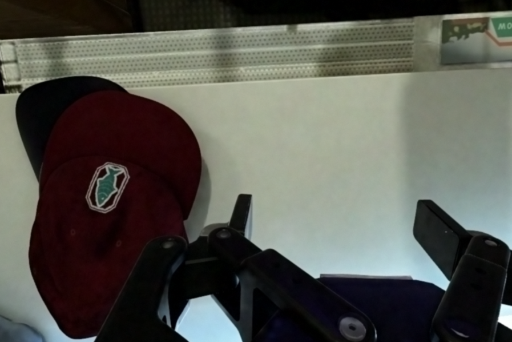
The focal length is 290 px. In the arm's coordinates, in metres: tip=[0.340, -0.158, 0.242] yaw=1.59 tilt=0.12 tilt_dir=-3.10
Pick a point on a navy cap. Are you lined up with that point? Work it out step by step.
Navy cap: at (39, 101)
Spot straight below the gripper: (299, 145)
Gap right in the picture ≈ -0.310 m
Gap up in the picture ≈ 0.049 m
Picture right, in the arm's axes = (cos(yaw), sin(yaw)) = (cos(1.59), sin(1.59)) = (-0.019, 1.000)
Picture up, in the arm's axes = (-sin(yaw), cos(yaw)) = (-1.000, -0.019)
Move = gap right × picture right + gap up × picture up = -0.310 × (-0.019, 1.000) + 0.049 × (-1.000, -0.019) = (-0.043, -0.311) m
Target = tip + move = (0.340, -0.158) + (-0.043, -0.311) = (0.297, -0.469) m
Distance to move = √((-0.043)² + (-0.311)²) = 0.314 m
Lined up (within 0.02 m)? 0.314 ≥ 0.02, so no
